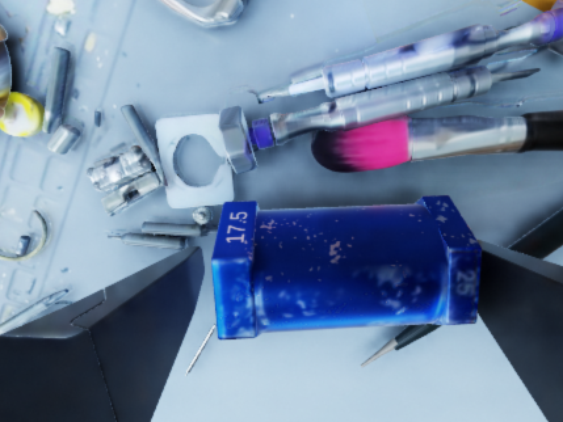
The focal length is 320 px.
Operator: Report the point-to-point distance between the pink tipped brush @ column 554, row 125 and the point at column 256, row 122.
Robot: about 0.097 m
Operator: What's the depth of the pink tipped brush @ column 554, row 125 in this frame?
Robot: about 0.095 m
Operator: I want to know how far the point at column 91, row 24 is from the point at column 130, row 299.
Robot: about 0.093 m
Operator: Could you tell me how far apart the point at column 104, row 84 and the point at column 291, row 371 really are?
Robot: about 0.129 m
